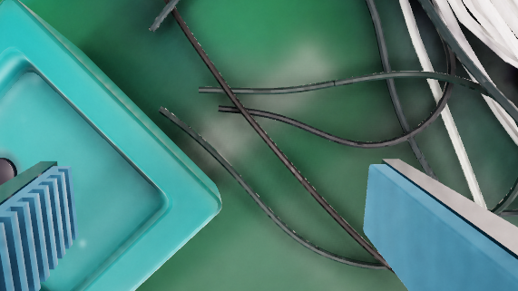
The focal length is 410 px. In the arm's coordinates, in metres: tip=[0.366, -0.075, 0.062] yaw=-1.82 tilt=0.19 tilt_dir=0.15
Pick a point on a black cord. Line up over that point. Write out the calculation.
Black cord: pixel (418, 128)
Going straight down, the gripper lands at: (235, 152)
Gap right in the image ≈ 0.083 m
Gap up in the image ≈ 0.012 m
Image right, in the arm's axes = (cos(yaw), sin(yaw)) = (cos(-1.82), sin(-1.82)) = (-0.247, -0.969)
Image up, in the arm's axes = (-sin(yaw), cos(yaw)) = (0.969, -0.247)
Move = gap right * image right + gap up * image up = 0.083 * (-0.247, -0.969) + 0.012 * (0.969, -0.247) = (-0.009, -0.083) m
Goal = tip + move = (0.366, -0.075) + (-0.009, -0.083) = (0.357, -0.158) m
Distance to move = sqrt((-0.009)^2 + (-0.083)^2) = 0.083 m
Already lined up (within 0.02 m)? 0.083 >= 0.02, so no
